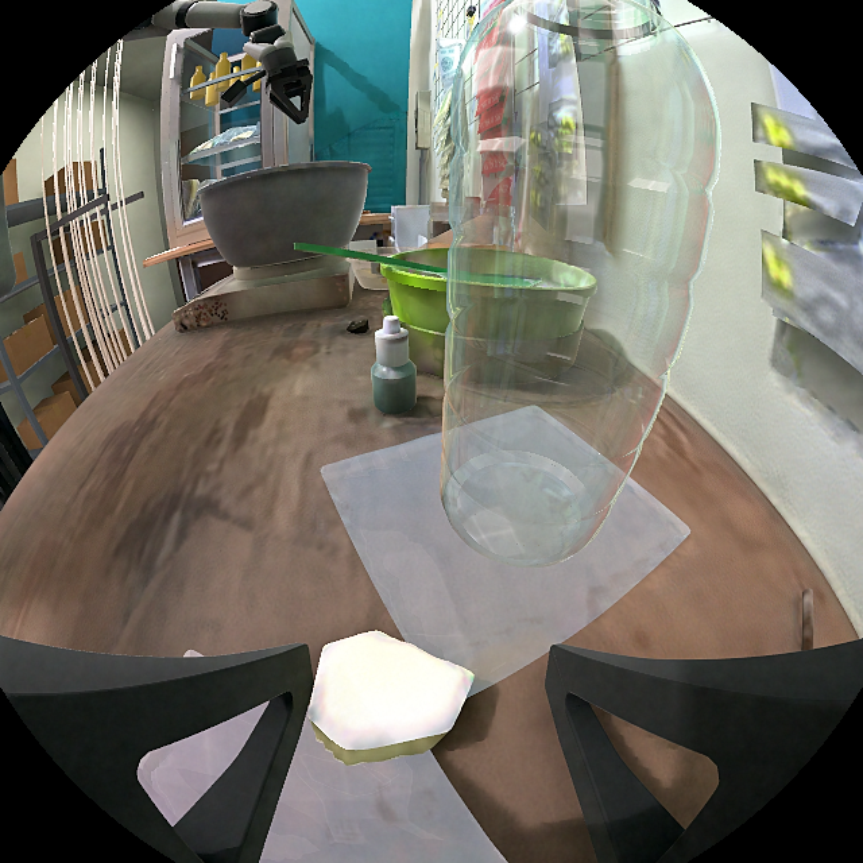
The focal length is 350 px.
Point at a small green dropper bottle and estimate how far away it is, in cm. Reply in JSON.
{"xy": [399, 394], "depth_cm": 17.7}
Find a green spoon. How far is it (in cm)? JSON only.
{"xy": [424, 269], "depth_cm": 21.0}
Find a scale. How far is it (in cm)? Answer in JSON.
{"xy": [304, 290], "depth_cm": 31.8}
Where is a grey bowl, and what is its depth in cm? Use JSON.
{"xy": [325, 204], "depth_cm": 26.1}
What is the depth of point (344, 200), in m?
0.275
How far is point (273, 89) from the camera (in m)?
0.296
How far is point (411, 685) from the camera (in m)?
0.068
